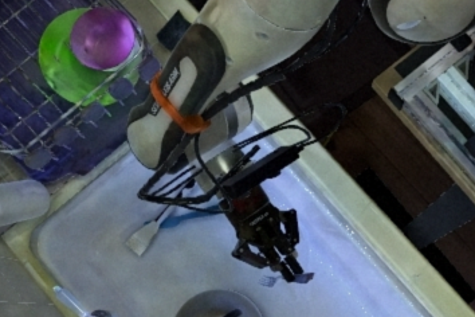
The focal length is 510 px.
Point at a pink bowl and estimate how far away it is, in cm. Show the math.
Pixel: (101, 32)
Opposite edges: (102, 6), (102, 69)
Size in the image = 69 - 6 = 63 px
Actual size ~ 10.4 cm
Depth = focal length * actual size / size in the image = 510 * 10.4 / 63 = 84.2 cm
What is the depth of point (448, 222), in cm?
132.9
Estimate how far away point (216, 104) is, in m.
0.60
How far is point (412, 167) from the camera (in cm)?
192.0
